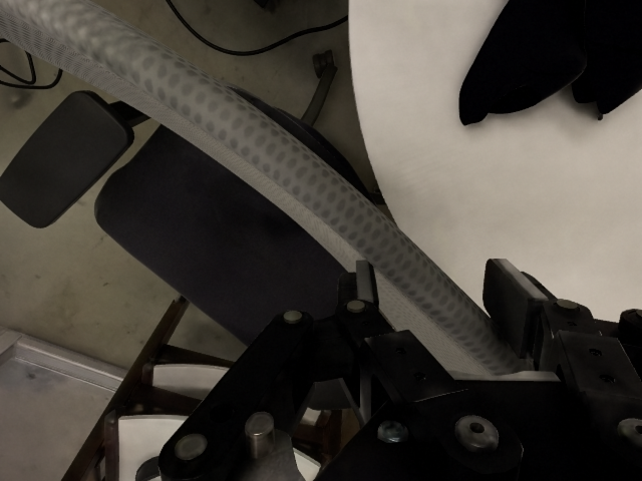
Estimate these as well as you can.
deeper of point 318,421 and point 73,256: point 73,256
distance point 117,363 to point 612,68 (millimeters): 1655
point 612,68 z-depth (millimeters): 342
